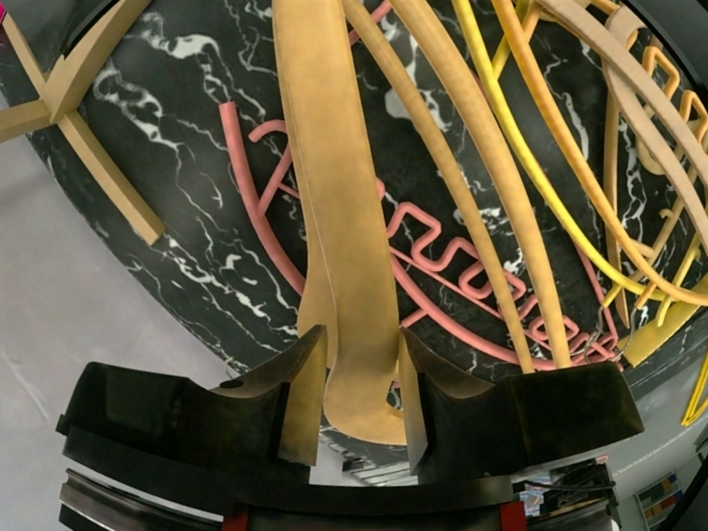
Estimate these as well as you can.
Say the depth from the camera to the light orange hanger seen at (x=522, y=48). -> About 0.104 metres from the camera.
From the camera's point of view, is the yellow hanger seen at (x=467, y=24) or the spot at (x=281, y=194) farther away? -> That would be the spot at (x=281, y=194).
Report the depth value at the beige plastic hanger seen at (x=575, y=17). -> The camera is 0.084 metres from the beige plastic hanger seen at (x=575, y=17).
